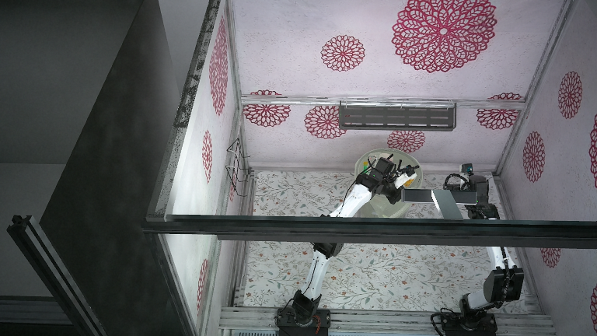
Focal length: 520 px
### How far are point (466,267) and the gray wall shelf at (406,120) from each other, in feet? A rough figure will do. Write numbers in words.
Two feet.

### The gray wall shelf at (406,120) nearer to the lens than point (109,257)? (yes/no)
No.

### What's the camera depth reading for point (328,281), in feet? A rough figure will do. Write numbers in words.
Seven feet.

